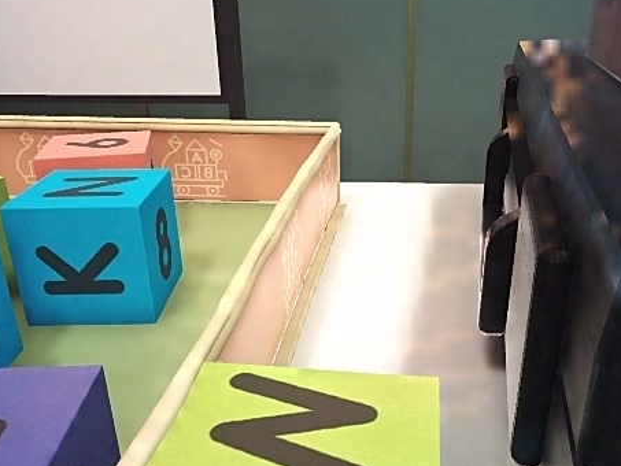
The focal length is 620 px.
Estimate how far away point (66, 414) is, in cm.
11.4
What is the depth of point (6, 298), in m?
0.213
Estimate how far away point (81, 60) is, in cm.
121.5
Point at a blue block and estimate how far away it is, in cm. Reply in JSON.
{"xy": [77, 222], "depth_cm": 22.3}
